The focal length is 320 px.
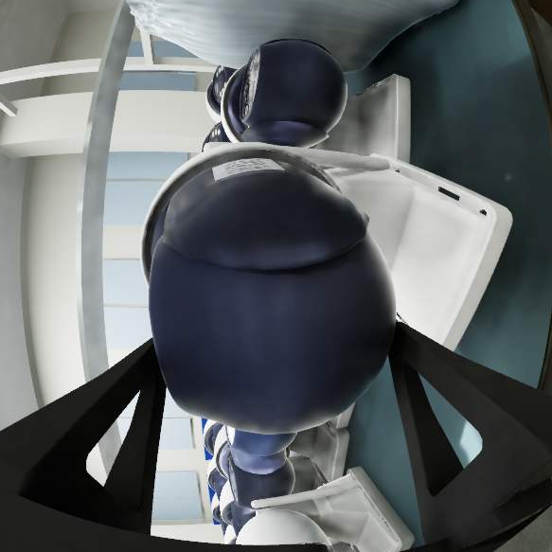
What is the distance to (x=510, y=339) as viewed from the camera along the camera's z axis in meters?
0.182

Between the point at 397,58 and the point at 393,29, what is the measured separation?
0.052m

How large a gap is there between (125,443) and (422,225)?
7.72 inches

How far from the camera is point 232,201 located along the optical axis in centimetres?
9.0

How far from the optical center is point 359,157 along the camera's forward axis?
21.9cm

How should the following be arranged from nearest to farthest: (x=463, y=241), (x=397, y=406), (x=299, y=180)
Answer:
1. (x=299, y=180)
2. (x=463, y=241)
3. (x=397, y=406)

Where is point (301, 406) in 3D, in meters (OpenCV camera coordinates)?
(0.007, 0.037, 0.084)

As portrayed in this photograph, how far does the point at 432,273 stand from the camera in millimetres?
180

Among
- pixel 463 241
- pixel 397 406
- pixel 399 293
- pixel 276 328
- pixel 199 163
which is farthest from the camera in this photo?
pixel 397 406

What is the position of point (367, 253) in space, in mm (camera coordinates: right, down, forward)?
(28, -7, 93)

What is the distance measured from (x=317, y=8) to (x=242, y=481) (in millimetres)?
519

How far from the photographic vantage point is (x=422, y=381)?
10.86 inches

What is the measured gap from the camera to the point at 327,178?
0.149 m

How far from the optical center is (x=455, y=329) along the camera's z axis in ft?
0.564

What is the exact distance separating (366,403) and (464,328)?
0.783 feet

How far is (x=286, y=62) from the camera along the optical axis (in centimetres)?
19.7

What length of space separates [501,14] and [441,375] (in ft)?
0.919

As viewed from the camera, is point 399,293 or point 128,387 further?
point 399,293

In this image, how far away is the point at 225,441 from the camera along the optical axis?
0.405 m

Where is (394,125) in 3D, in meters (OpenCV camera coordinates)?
(0.122, -0.154, 0.283)

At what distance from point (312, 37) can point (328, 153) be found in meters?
0.156

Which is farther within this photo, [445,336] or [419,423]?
[445,336]
